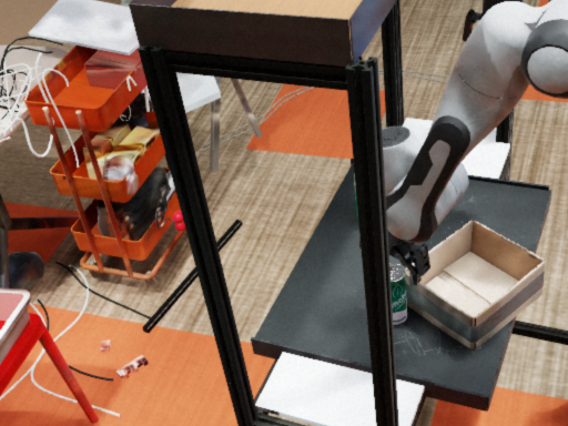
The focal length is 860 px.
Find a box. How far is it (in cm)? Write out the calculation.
Position in the image: (487, 287)
Edge pixels: (427, 320), (518, 244)
Span in pixels = √((518 - 427)² + (320 - 244)²) = 119 px
Real span ≈ 24.4 cm
Distance from the camera = focal length × real span / span in pixels = 860 × 24.4 / 119 = 176.3 cm
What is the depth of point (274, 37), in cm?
102.9
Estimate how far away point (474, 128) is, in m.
1.268
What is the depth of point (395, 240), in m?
1.586
